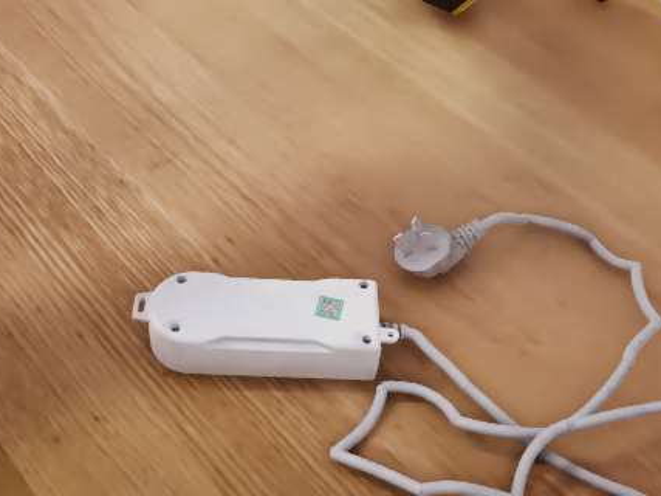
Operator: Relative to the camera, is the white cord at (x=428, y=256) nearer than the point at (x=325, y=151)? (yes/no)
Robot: Yes.
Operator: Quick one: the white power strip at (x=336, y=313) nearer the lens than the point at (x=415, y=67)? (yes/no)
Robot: Yes.
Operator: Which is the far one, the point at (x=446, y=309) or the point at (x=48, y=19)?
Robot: Of the point at (x=446, y=309) and the point at (x=48, y=19), the one with the larger depth is the point at (x=48, y=19).
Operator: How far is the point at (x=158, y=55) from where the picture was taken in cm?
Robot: Seen from the camera, the point at (x=158, y=55) lies at a depth of 71 cm.
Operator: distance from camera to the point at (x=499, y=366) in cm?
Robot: From the viewpoint of this photo, the point at (x=499, y=366) is 53 cm away.
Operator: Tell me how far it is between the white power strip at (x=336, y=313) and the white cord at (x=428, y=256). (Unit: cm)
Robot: In the real scene, the white power strip at (x=336, y=313) and the white cord at (x=428, y=256) are separated by 8 cm, point to point.
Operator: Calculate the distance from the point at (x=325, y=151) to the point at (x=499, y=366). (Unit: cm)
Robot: The vector from the point at (x=325, y=151) to the point at (x=499, y=366) has a length of 21 cm.
